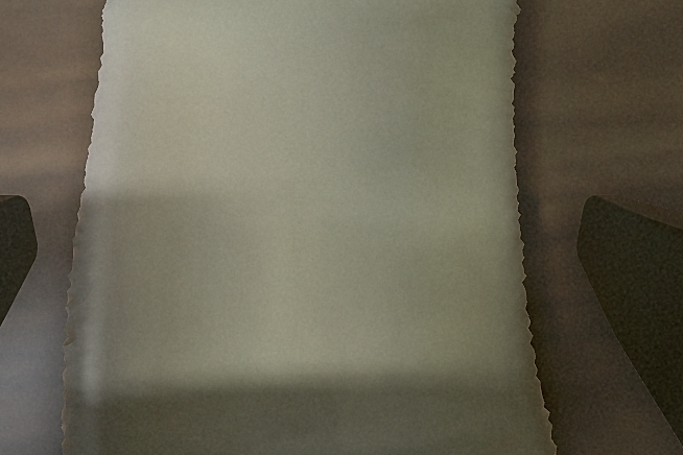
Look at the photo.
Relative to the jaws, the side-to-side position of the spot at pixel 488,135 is 0.030 meters right.
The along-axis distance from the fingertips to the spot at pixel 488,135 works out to 0.008 meters.
